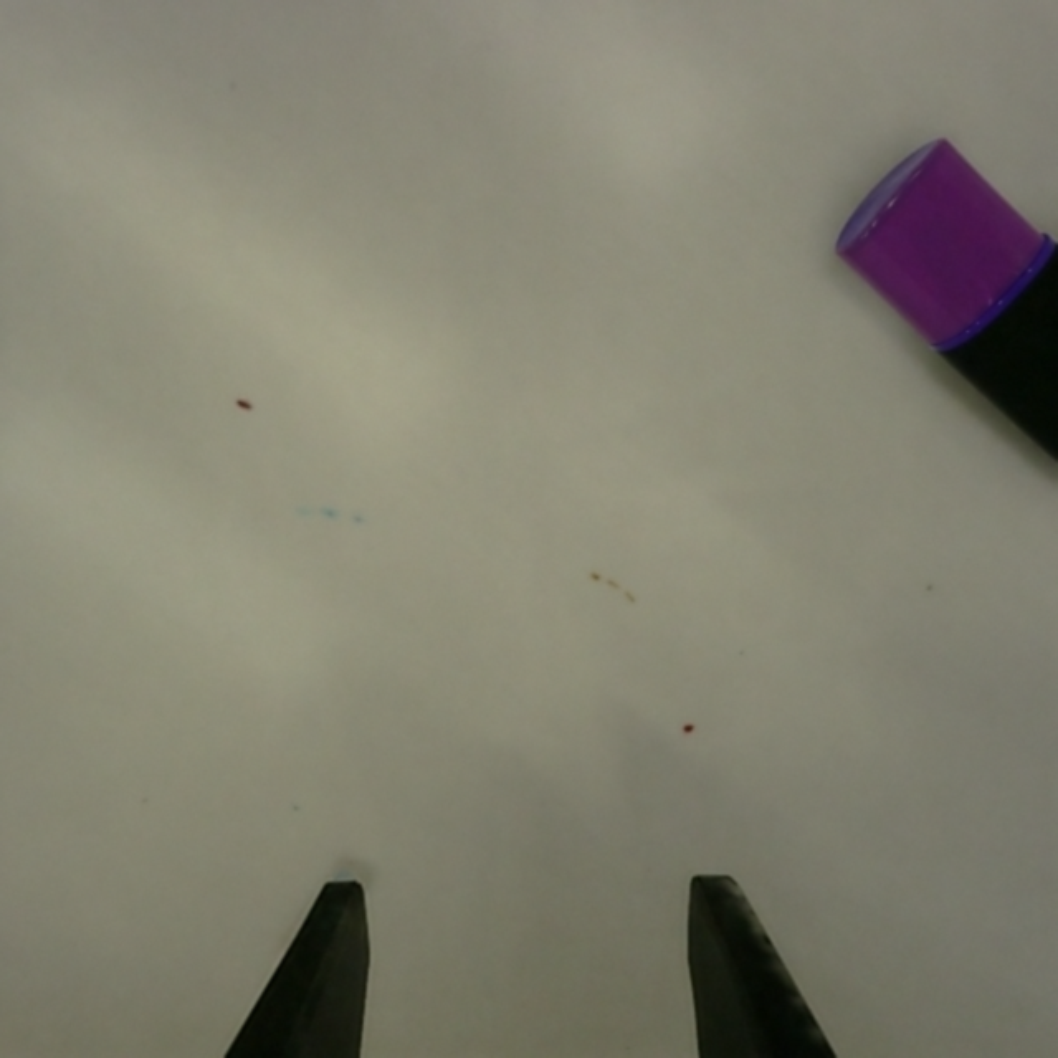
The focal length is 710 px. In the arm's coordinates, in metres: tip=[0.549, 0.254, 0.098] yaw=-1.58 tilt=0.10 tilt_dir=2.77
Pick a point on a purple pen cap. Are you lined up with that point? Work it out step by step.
Purple pen cap: at (911, 220)
Where the gripper would land: (541, 639)
Offset right in the picture ≈ 0.069 m
Offset up in the picture ≈ 0.098 m
Picture right, in the arm's axes = (cos(yaw), sin(yaw)) = (cos(-1.58), sin(-1.58)) = (-0.009, -1.000)
Picture up, in the arm's axes = (-sin(yaw), cos(yaw)) = (1.000, -0.009)
Move = offset right · picture right + offset up · picture up = 0.069 · (-0.009, -1.000) + 0.098 · (1.000, -0.009) = (0.097, -0.070) m
New position = tip + move = (0.549, 0.254) + (0.097, -0.070) = (0.646, 0.184) m
Length of the move = √(0.097² + (-0.070)²) = 0.120 m
Lined up (within 0.02 m)? 0.120 ≥ 0.02, so no
